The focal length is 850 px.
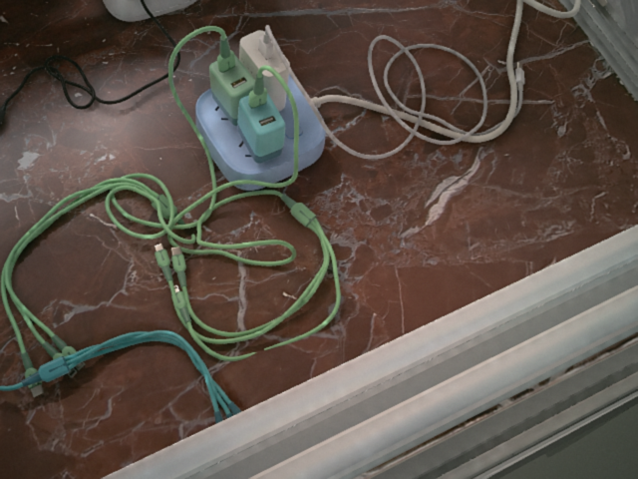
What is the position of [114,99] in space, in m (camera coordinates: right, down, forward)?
(-0.186, -0.127, 0.767)

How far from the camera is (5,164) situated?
729 mm

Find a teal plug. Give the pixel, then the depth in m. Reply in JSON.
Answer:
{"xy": [265, 124], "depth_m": 0.681}

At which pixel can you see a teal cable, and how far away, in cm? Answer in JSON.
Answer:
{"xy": [50, 367], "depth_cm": 63.7}

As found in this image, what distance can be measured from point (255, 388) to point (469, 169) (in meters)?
0.280

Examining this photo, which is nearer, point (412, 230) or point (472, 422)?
point (472, 422)

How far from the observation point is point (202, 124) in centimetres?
72.6

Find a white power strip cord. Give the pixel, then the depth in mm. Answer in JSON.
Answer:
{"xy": [509, 53], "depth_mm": 820}

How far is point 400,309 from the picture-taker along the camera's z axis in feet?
2.301

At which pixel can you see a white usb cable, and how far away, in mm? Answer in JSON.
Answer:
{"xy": [396, 118], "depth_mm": 728}

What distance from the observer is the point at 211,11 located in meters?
0.821

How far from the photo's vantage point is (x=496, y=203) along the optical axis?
755 mm

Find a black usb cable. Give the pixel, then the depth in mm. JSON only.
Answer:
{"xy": [48, 68], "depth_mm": 768}

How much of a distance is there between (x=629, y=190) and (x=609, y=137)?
0.057 m

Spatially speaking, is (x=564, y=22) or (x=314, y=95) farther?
(x=564, y=22)

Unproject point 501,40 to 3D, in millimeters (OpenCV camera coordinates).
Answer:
(181, -196, 836)

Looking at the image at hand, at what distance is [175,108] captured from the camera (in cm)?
76.9

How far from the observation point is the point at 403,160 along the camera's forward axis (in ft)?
2.513

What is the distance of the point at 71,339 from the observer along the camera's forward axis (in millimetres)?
666

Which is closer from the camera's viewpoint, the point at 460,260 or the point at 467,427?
the point at 467,427

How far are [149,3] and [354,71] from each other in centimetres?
20.2

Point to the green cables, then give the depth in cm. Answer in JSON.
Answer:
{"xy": [177, 263], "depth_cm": 69.2}

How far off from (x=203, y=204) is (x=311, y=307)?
13.1 centimetres
